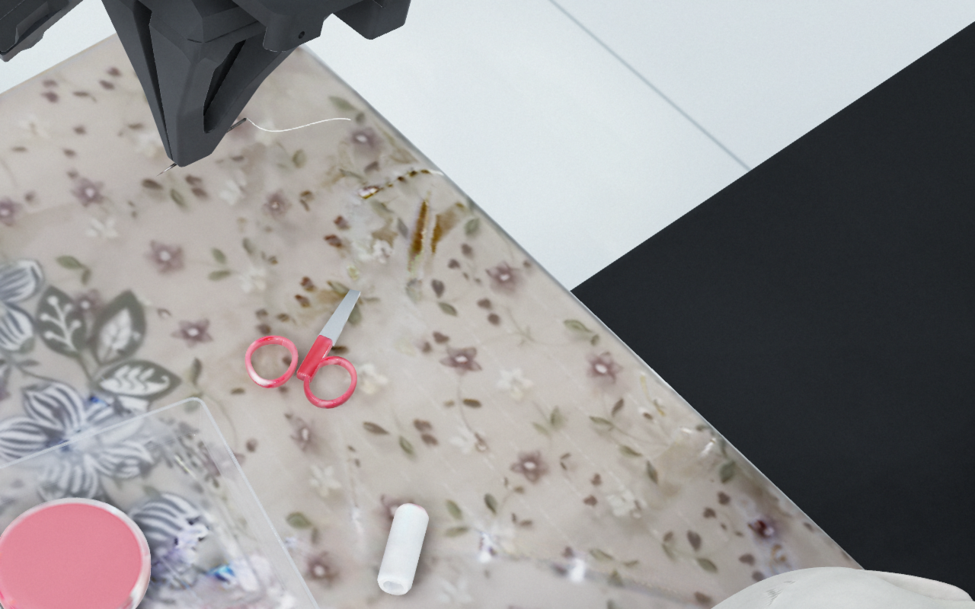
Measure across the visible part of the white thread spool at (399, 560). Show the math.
True span ≈ 3.0 cm
Edge pixels: (391, 594), (414, 503)
Span in pixels = √((414 − 391)² + (594 − 503)²) = 94 px
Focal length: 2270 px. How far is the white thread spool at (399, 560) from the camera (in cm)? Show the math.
Depth = focal length × true span ÷ span in pixels = 2270 × 3.0 ÷ 94 = 72.4 cm
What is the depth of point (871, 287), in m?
1.402
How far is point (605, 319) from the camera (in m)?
1.362
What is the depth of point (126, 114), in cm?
81.1
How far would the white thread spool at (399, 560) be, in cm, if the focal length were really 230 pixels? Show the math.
Depth = focal length × true span ÷ span in pixels = 230 × 3.0 ÷ 94 = 7.3 cm
